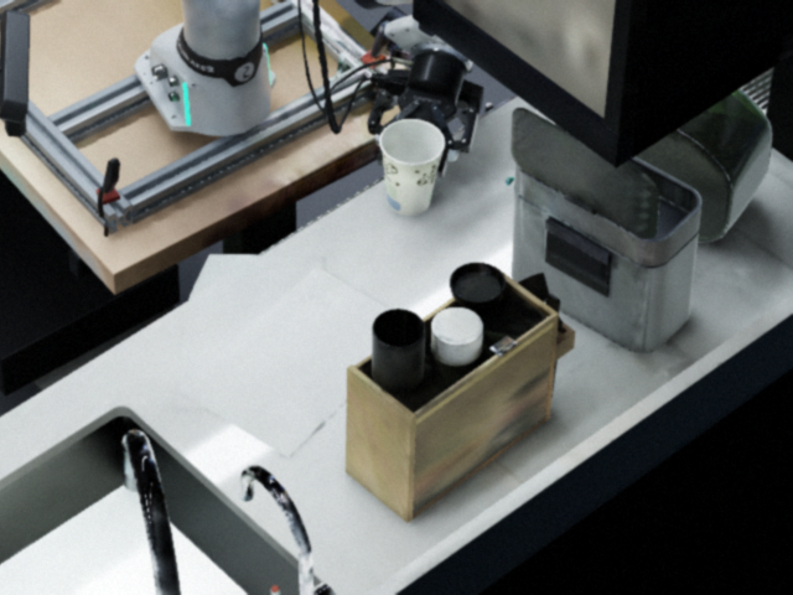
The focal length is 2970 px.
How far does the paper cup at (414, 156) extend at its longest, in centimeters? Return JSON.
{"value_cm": 13}
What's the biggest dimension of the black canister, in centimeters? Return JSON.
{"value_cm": 10}
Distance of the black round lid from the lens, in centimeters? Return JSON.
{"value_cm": 375}
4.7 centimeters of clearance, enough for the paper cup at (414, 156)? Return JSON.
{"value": false}
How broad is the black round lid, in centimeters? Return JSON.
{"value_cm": 7}
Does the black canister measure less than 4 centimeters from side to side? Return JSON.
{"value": false}
